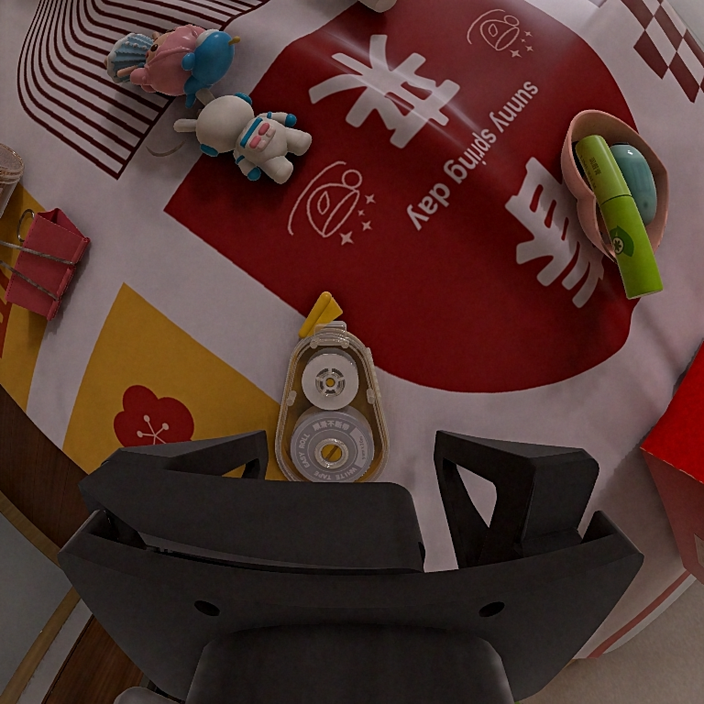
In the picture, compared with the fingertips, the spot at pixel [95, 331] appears higher.
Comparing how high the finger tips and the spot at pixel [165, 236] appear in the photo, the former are lower.
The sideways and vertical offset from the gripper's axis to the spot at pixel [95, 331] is 5.1 in left and 1.9 in up.
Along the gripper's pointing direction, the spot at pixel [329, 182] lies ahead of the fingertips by 0.5 in.
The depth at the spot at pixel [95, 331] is 5.5 in.
